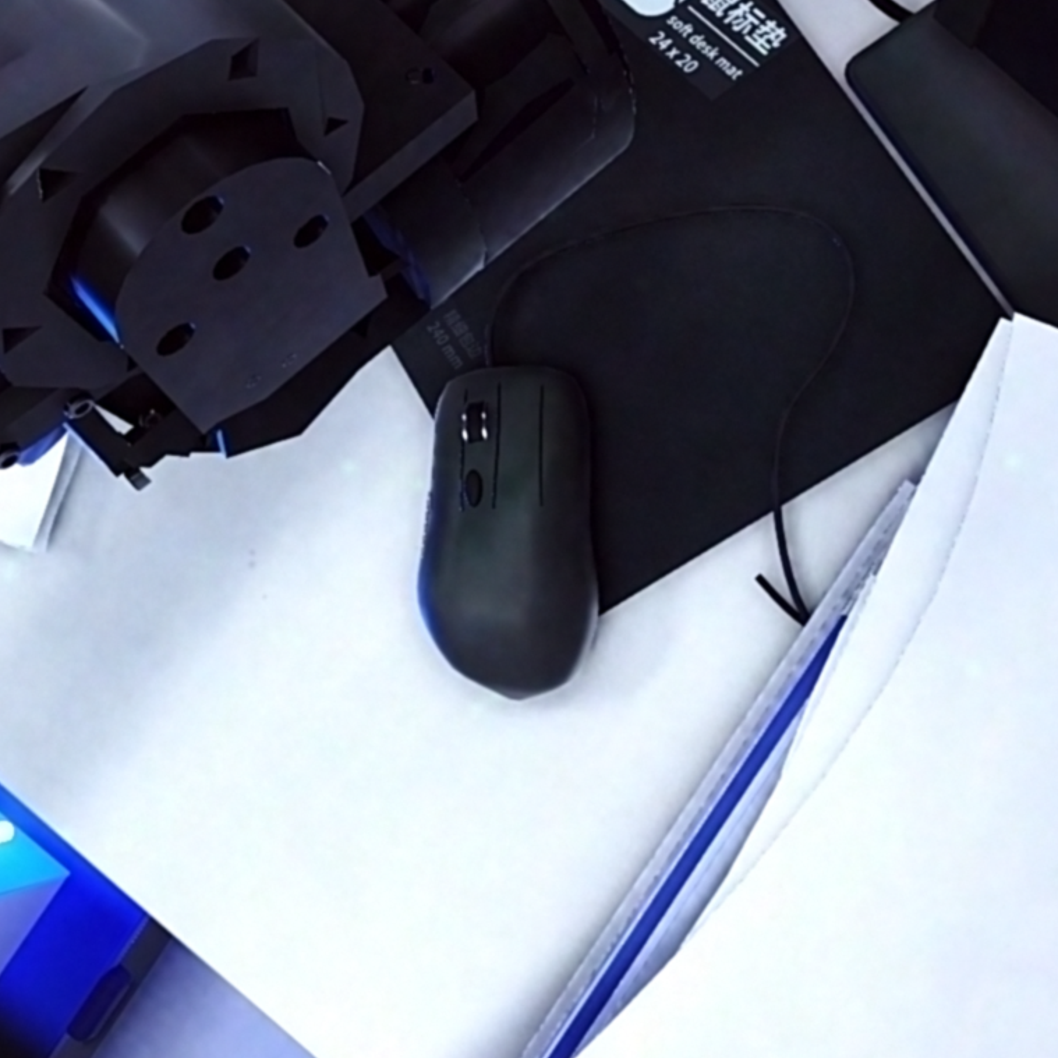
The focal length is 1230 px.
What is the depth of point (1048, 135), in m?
0.469
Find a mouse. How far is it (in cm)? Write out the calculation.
Pixel: (494, 503)
Edge pixels: (506, 366), (506, 698)
Apparent span = 698 - 366 = 332 px
Physical span: about 12.2 cm
Depth = focal length * physical span / apparent span = 1230 * 12.2 / 332 = 45.2 cm
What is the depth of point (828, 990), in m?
0.321
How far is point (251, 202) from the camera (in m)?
0.154
